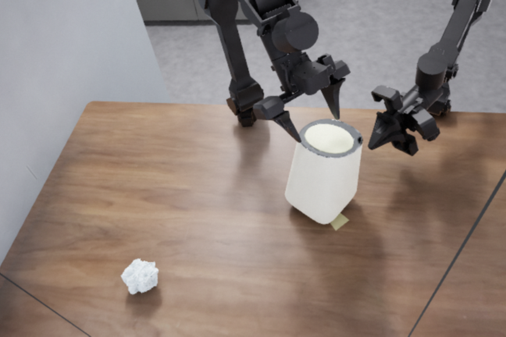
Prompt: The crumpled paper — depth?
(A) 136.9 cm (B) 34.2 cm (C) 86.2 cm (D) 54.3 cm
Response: C

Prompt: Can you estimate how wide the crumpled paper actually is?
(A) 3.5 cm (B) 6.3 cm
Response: B

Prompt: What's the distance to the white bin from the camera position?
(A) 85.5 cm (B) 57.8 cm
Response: A

